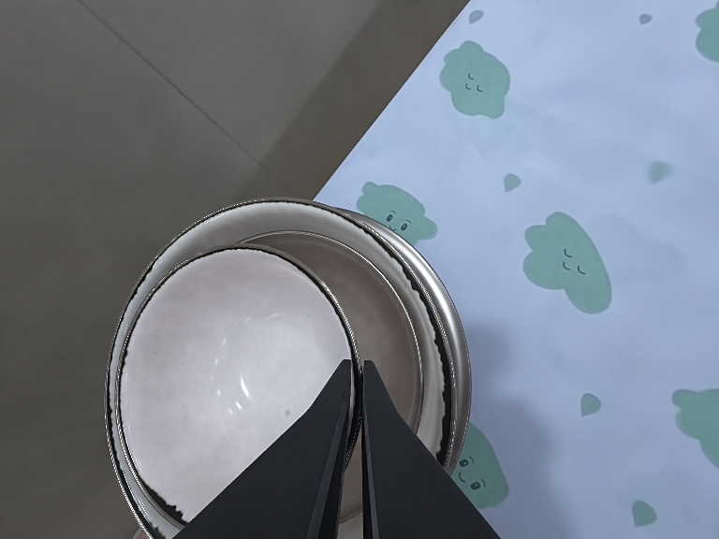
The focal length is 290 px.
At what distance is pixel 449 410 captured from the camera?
4.01 inches

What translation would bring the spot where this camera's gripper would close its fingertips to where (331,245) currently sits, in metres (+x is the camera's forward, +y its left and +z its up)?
(0.027, 0.012, 0.049)

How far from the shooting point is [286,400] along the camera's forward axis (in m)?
0.150

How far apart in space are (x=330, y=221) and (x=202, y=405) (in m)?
0.113

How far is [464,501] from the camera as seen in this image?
4.3 cm

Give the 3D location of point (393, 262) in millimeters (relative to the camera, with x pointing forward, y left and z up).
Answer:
(115, -14, 3)

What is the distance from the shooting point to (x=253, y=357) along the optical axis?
6.23 inches

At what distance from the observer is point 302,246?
6.02 inches

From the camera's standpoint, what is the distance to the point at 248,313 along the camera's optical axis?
0.518ft

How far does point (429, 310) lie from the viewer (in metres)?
0.108

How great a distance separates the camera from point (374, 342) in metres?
0.167

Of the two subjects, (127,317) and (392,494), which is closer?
(392,494)

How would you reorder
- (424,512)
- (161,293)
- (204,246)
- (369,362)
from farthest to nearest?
(204,246)
(161,293)
(369,362)
(424,512)

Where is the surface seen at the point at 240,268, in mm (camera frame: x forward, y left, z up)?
(132, 55, 1)

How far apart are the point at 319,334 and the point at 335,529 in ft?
0.280

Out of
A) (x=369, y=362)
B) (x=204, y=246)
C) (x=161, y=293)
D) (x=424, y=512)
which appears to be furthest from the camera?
(x=204, y=246)

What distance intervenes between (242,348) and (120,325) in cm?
5.8

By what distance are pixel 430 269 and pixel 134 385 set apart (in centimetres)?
14.3

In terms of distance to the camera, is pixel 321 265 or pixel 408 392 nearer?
pixel 408 392

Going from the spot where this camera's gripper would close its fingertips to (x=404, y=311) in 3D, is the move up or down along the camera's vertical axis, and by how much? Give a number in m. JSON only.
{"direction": "up", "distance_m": 0.021}

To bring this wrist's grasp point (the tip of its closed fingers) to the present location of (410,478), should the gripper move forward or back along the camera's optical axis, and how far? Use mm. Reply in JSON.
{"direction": "back", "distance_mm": 56}

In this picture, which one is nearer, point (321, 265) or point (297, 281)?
point (297, 281)

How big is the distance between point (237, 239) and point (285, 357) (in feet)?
0.230

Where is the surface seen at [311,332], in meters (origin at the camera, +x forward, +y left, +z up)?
(0.152, 0.026, -0.034)

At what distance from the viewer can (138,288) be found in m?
0.142

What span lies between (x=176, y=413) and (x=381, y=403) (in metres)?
0.117

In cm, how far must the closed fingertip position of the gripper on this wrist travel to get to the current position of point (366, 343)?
6.7
